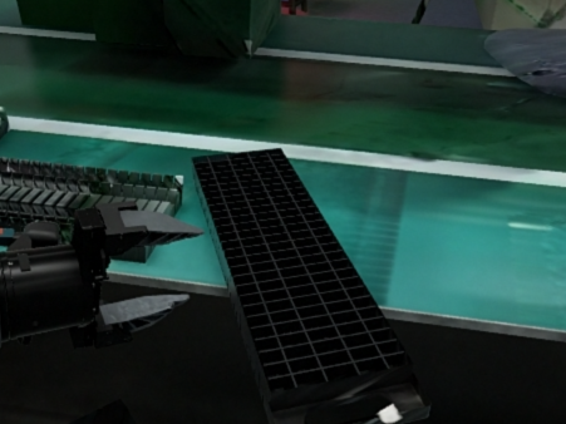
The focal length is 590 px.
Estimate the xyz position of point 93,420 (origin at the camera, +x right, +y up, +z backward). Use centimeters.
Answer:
(-38.0, -42.0, -119.0)

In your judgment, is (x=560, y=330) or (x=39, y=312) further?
(x=560, y=330)

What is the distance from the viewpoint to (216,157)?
798 millimetres

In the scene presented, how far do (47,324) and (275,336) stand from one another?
18.4 cm

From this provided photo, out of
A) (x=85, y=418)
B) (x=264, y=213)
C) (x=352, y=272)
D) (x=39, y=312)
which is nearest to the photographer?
(x=39, y=312)

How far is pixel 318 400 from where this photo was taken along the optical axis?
479 millimetres

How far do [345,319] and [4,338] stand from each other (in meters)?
0.283

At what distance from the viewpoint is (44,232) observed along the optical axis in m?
0.504

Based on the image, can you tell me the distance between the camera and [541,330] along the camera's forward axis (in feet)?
1.869

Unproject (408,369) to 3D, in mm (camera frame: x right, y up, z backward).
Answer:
(106, -133, -488)

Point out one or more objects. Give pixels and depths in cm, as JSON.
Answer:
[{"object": "black rack", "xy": [304, 282], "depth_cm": 58.7}]

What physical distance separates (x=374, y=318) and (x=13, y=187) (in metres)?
0.478

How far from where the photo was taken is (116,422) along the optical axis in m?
1.175

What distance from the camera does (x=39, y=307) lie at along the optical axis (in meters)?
0.442

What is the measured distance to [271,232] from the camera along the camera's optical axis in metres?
0.656

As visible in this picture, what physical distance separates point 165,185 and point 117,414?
2.147 ft

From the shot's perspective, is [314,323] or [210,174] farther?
[210,174]

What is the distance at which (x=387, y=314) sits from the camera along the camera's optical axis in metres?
0.597
